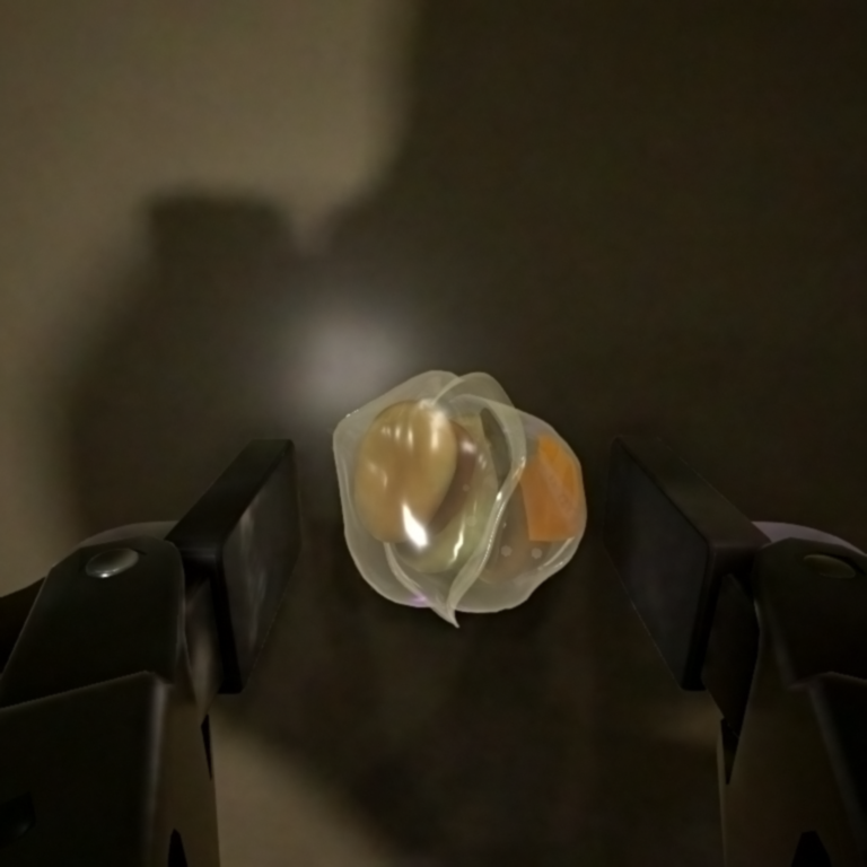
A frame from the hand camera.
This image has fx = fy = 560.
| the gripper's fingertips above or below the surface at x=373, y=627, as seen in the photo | above |
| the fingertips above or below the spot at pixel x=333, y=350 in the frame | below |
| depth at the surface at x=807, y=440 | 11.5 cm |
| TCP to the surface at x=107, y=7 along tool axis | 1.2 cm |
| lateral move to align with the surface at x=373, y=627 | left: 1.8 cm |
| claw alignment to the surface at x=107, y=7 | left: 5.5 cm, then up: 7.7 cm |
